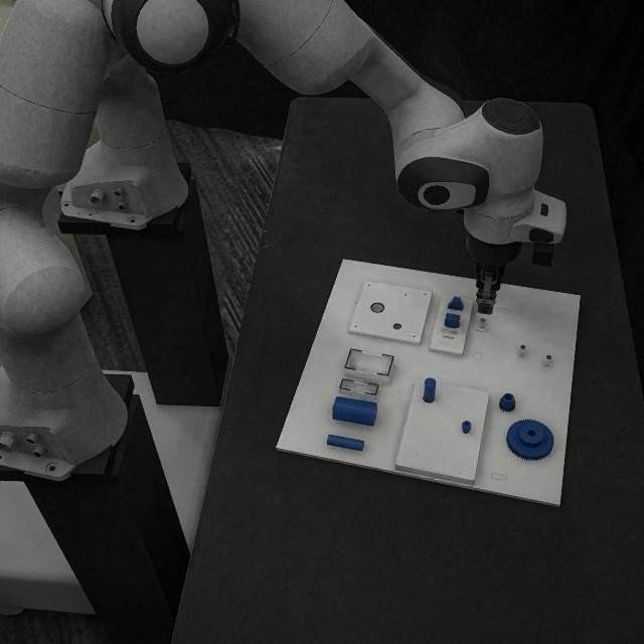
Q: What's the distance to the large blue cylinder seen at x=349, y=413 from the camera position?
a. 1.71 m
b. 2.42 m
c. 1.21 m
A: c
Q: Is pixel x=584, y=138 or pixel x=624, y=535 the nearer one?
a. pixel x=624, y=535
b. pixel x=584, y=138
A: a
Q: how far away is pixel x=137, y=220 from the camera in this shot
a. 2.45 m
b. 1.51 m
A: b
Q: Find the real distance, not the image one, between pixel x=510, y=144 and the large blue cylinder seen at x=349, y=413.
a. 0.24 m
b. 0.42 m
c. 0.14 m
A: b
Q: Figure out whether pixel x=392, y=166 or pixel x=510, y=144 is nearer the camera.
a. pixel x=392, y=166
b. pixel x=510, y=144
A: b
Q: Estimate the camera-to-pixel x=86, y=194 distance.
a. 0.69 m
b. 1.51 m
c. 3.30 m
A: b
